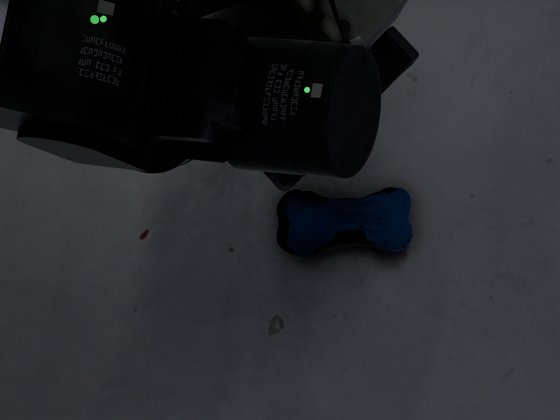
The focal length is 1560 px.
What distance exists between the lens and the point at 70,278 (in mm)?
937

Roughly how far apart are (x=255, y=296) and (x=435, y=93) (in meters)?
0.164

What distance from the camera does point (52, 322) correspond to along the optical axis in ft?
3.066

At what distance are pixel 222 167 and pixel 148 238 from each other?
62mm

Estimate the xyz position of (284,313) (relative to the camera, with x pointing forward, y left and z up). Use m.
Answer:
(0.929, -0.003, -0.062)

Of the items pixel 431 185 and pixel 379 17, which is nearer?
pixel 379 17

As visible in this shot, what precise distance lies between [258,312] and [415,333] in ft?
0.310

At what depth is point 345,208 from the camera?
916 millimetres

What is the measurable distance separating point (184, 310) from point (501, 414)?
0.198 metres

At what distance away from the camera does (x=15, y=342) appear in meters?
0.934

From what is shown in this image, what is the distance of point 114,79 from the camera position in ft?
1.959

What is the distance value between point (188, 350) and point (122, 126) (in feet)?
1.137

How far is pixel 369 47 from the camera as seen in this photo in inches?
25.89

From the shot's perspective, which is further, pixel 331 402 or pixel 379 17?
pixel 331 402

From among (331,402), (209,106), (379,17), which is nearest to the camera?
(209,106)

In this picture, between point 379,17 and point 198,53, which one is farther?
point 379,17

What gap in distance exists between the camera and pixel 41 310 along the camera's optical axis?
0.936 meters

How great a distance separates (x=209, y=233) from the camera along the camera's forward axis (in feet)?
3.074

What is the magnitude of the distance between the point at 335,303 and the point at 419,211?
2.93 inches

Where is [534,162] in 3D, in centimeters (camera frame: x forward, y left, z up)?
(93.3, -15.2, 2.9)

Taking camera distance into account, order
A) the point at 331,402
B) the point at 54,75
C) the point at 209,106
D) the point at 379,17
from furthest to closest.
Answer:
the point at 331,402 → the point at 379,17 → the point at 209,106 → the point at 54,75

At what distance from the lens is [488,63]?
942 millimetres

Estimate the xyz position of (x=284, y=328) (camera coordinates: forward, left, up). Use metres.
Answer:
(0.927, -0.002, -0.071)
